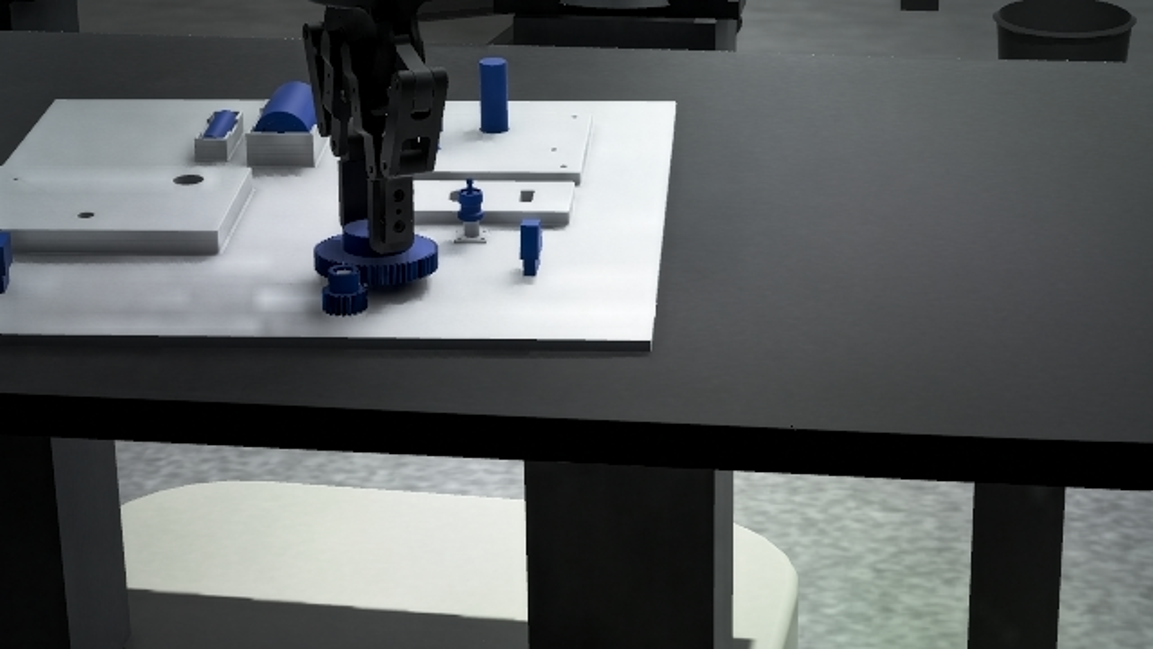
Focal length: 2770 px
The small blue gear at (x=341, y=296) is roughly 0.02 metres across.
Checking the blue cylinder at (x=494, y=80) against the small blue gear at (x=341, y=296), the farther from the camera turns out to be the blue cylinder.
